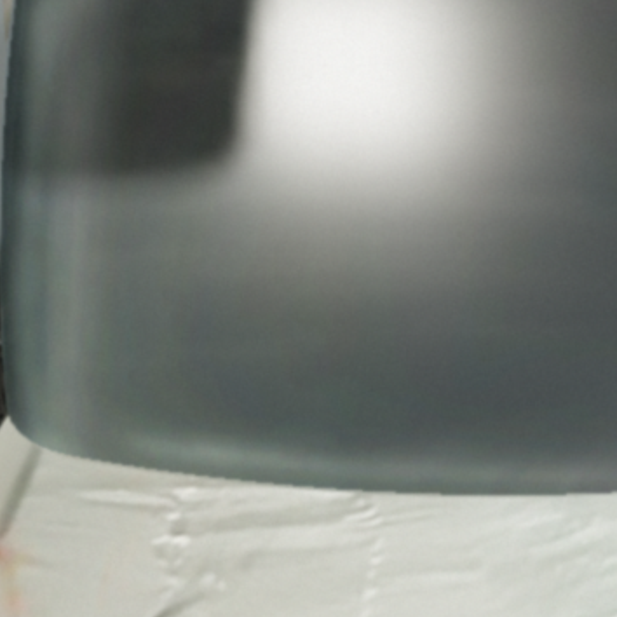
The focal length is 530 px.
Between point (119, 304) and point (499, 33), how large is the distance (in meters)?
0.092

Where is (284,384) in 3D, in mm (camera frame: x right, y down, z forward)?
(-5, 17, 116)

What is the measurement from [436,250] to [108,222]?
6.5cm

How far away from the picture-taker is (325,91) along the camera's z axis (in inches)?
3.55

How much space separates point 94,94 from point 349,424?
0.090m

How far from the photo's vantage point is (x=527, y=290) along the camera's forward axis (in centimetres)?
11.4

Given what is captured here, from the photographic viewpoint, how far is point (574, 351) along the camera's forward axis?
0.406 ft

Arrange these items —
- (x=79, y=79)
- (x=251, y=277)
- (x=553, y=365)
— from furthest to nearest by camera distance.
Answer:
1. (x=553, y=365)
2. (x=251, y=277)
3. (x=79, y=79)

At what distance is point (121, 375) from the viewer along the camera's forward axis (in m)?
0.110

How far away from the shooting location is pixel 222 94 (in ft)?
0.289

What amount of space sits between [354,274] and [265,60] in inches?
1.76

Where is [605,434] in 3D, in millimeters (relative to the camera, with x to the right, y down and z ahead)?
(89, 37, 140)

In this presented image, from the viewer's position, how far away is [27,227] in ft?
0.312

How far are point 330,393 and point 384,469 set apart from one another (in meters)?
0.030

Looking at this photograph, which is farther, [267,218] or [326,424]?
[326,424]

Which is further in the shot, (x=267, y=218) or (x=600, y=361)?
(x=600, y=361)

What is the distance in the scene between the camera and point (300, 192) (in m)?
0.098

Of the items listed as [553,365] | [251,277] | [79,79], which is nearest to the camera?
[79,79]

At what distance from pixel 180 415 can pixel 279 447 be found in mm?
25

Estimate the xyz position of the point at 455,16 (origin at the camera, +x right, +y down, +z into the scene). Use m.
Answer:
(0.029, -0.053, 0.087)

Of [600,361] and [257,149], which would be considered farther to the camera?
[600,361]

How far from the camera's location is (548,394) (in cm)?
12.9

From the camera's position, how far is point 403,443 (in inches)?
5.06
